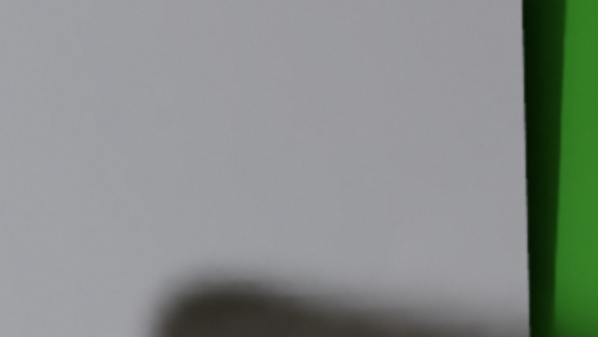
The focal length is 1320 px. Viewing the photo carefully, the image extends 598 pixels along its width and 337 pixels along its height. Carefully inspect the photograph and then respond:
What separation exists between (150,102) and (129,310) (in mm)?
19

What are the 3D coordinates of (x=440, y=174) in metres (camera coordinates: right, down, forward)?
(0.013, 0.001, 0.122)

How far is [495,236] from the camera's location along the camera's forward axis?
4.80 inches

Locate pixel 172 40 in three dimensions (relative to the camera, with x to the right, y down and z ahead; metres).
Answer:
(-0.012, -0.012, 0.122)

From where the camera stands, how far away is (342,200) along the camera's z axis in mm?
122

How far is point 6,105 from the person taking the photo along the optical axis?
122 millimetres

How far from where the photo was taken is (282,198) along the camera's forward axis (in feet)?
0.399

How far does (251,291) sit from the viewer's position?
12.1cm

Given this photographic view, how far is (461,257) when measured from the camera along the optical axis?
12.2cm

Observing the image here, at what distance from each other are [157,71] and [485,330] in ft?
0.127

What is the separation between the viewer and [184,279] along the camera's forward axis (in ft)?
0.398

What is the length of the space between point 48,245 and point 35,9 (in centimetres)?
2.2

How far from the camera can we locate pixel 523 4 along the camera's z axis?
0.129 metres
